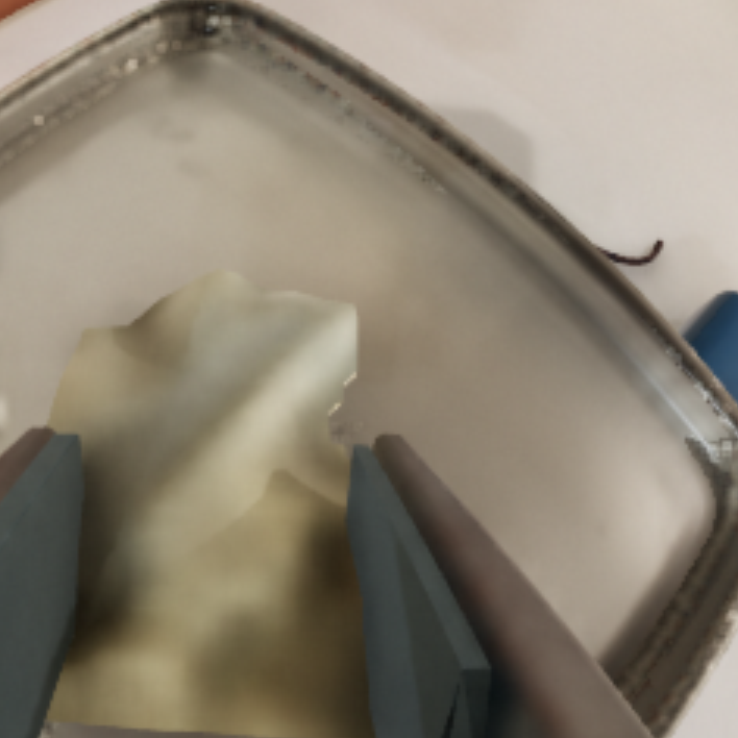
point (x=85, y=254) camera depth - 14 cm
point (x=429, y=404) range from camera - 15 cm
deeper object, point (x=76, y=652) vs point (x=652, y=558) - Point (x=652, y=558)
